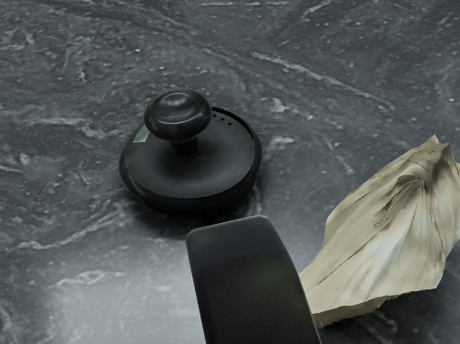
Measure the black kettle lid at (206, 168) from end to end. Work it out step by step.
Actual span ≈ 7.6 cm
Edges: (136, 128), (248, 193)
Apparent span = √((248 − 136)² + (193 − 128)²) = 129 px
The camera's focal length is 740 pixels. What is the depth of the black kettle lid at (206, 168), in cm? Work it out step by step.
Distance from the camera = focal length × actual span ÷ apparent span = 740 × 7.6 ÷ 129 = 43.6 cm
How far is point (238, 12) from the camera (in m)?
0.510
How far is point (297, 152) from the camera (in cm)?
43.1
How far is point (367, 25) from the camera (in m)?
0.496
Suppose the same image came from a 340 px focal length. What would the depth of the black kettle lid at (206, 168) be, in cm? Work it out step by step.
Distance from the camera = focal length × actual span ÷ apparent span = 340 × 7.6 ÷ 129 = 20.0 cm
